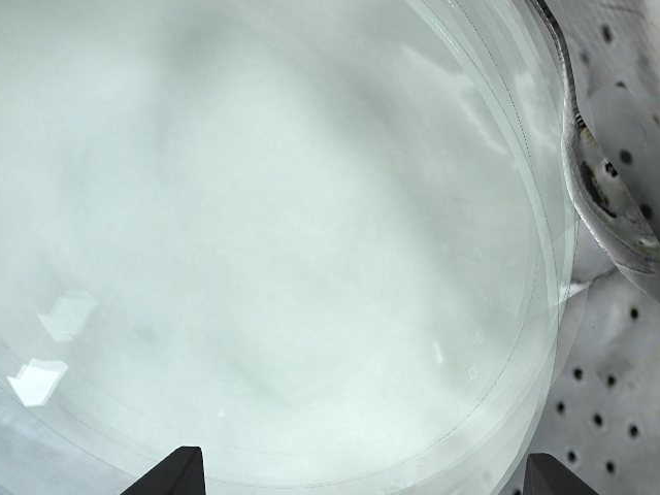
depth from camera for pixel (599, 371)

Around 25.0 cm.

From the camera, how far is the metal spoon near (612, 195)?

Around 19.2 cm.

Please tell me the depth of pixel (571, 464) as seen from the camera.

Around 26.1 cm.

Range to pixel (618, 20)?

Around 19.9 cm.

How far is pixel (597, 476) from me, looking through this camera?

Around 25.2 cm.

